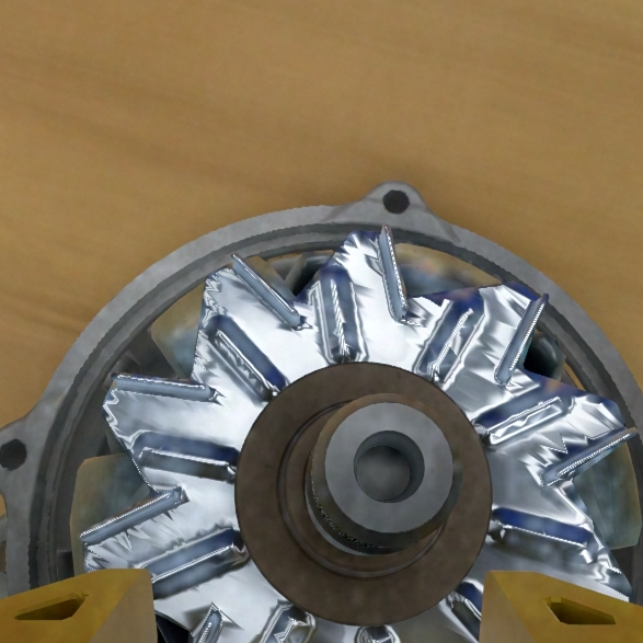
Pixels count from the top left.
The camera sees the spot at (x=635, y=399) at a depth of one hundred seventy-five millimetres.
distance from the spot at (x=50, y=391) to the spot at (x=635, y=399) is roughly one hundred twenty-three millimetres
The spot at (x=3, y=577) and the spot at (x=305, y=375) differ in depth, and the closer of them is the spot at (x=305, y=375).
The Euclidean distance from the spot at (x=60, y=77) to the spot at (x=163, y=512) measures one hundred forty-two millimetres.
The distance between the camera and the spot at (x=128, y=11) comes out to two hundred sixteen millimetres.
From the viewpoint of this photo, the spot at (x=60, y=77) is two hundred twenty millimetres away.
